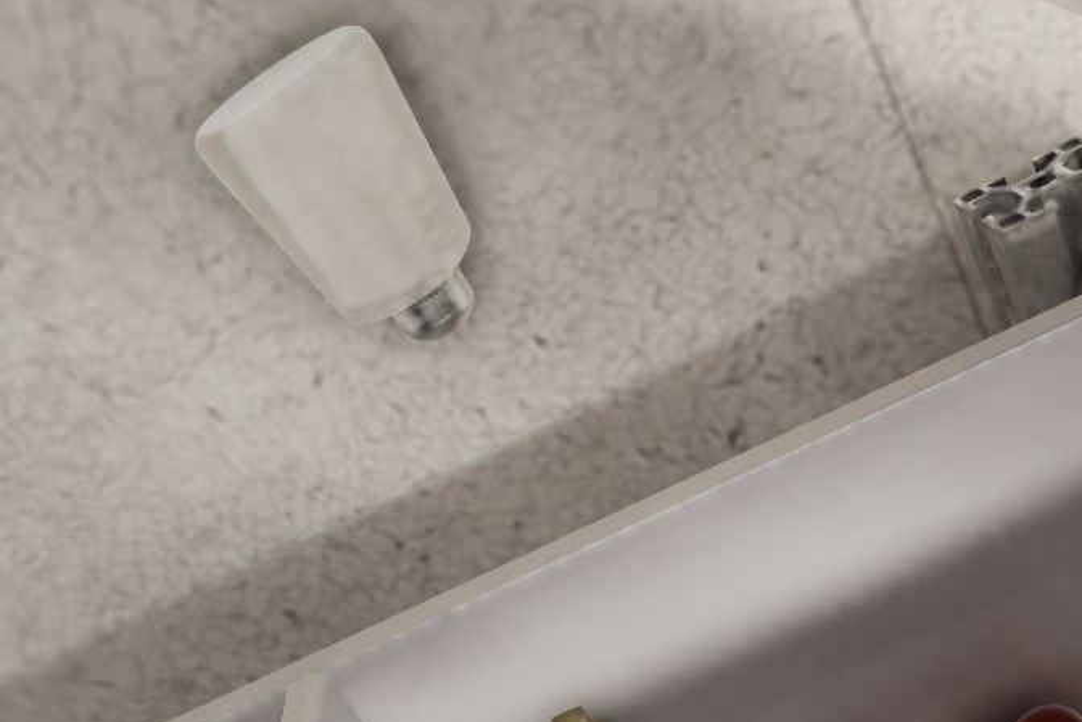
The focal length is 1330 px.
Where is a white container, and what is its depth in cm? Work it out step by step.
Position in the image: (319, 147)
Edge pixels: (267, 69), (445, 336)
Span in the image = √((445 − 267)² + (336 − 69)²) = 321 px
Actual span ≈ 7.6 cm
Depth = focal length × actual span ÷ span in the image = 1330 × 7.6 ÷ 321 = 31.5 cm
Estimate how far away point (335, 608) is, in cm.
41.0
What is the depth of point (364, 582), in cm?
40.7
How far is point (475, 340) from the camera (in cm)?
37.7
